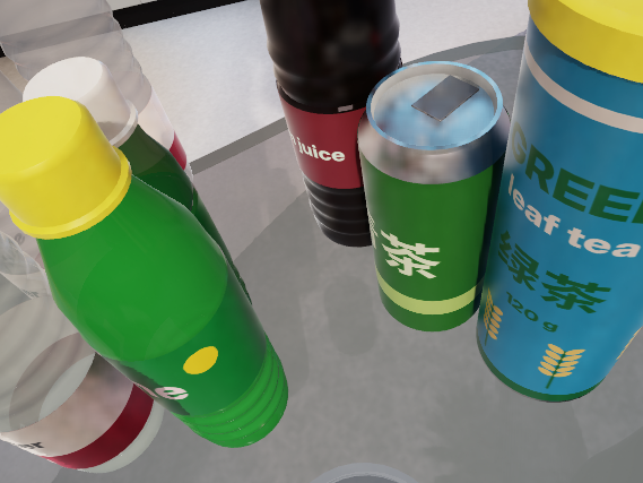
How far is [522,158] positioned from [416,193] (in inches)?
1.72

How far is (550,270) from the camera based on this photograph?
17.1 cm

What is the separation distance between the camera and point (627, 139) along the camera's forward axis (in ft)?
0.393

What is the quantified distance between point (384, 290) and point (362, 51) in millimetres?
118

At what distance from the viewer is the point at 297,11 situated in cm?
19.8

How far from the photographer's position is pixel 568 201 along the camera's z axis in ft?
0.475

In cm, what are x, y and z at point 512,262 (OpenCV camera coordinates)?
(6.9, 0.8, 18.8)

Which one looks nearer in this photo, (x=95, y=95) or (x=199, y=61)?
(x=95, y=95)

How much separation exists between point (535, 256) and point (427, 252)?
5.2 centimetres

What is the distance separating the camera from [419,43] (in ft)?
3.519

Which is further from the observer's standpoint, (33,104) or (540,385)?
(540,385)

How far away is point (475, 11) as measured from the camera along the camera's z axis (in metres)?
1.107

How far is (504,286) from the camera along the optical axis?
7.99 inches

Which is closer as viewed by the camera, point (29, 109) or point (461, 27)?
point (29, 109)

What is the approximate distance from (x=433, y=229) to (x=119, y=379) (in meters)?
0.150

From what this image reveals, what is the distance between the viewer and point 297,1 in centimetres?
19.6

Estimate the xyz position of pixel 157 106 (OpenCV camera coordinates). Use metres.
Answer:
(-0.100, -0.082, 0.320)
